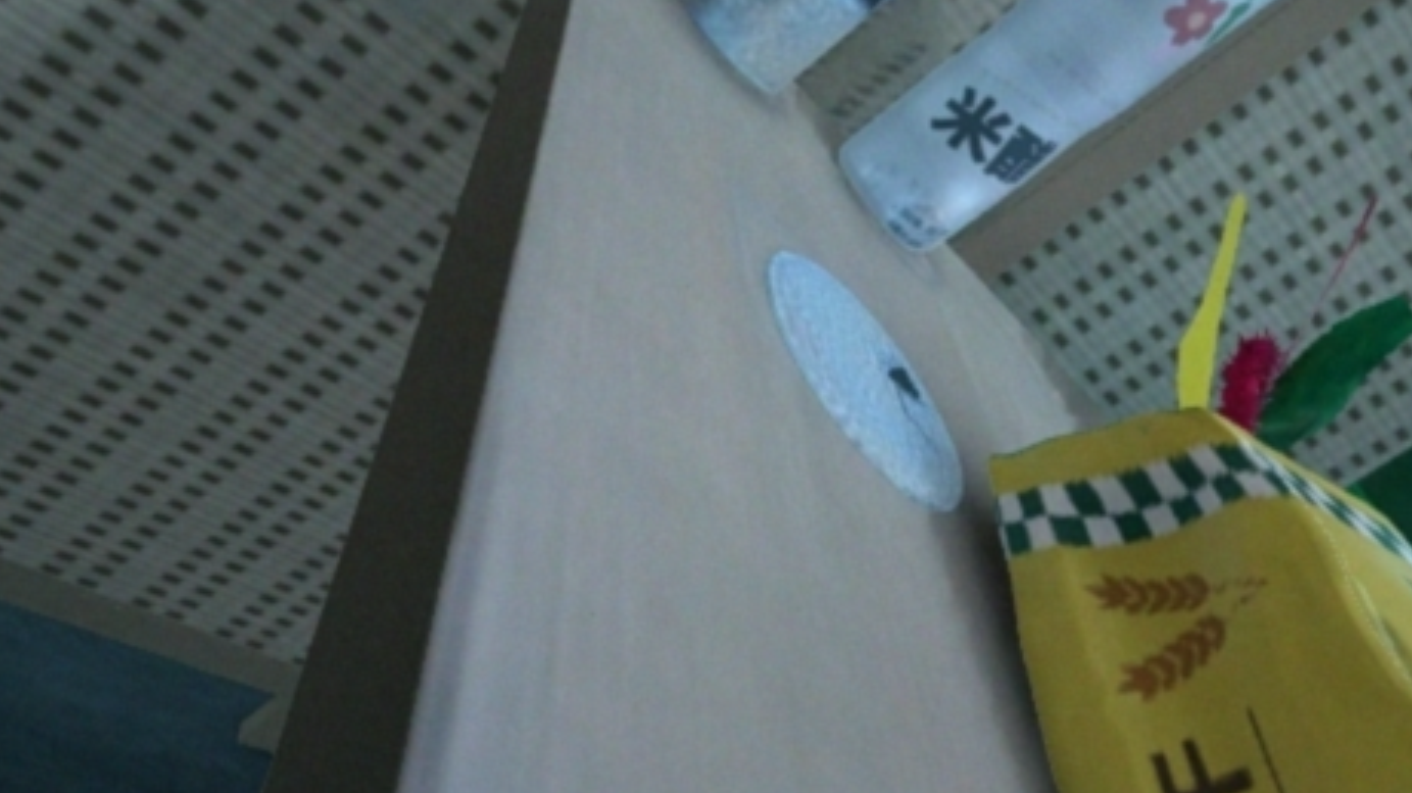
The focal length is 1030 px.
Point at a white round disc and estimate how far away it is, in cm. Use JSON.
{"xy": [883, 414], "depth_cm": 23.9}
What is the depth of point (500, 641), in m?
0.104
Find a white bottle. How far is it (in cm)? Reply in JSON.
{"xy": [969, 111], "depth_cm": 37.0}
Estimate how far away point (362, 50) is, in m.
0.507
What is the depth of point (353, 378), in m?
0.630
